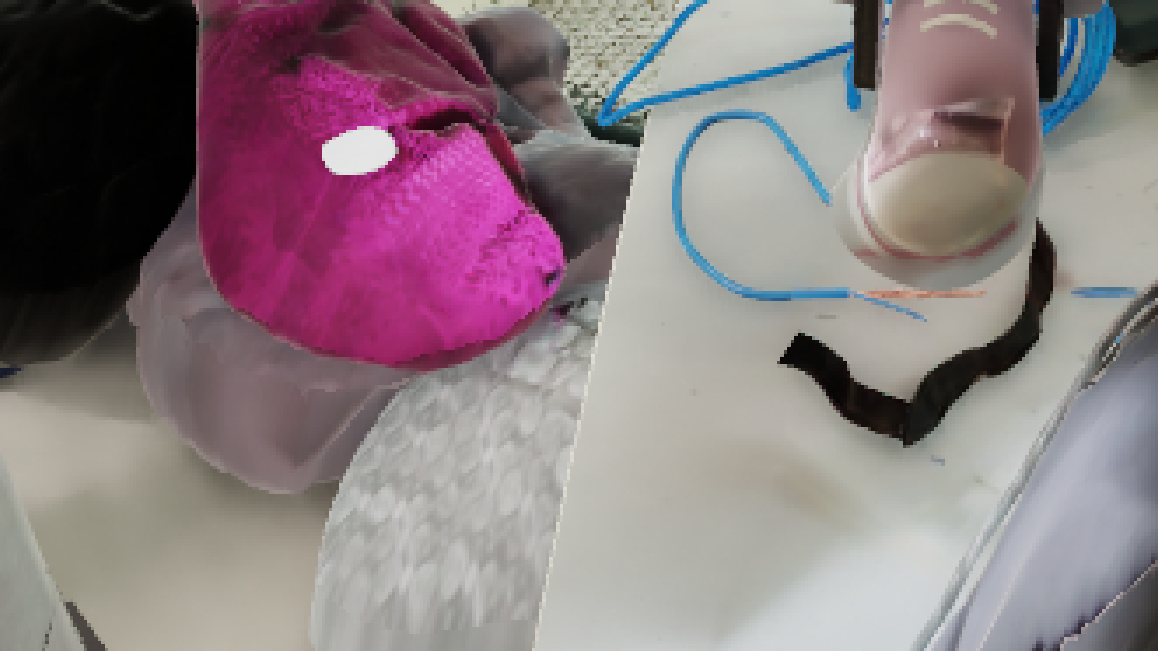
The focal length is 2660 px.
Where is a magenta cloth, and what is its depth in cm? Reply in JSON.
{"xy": [327, 232], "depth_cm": 131.5}
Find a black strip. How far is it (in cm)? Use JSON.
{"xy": [879, 404], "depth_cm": 96.5}
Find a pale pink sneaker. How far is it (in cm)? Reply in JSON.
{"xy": [960, 61], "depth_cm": 76.0}
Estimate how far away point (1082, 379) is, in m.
0.704
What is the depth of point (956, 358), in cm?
98.0
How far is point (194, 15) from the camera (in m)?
1.415
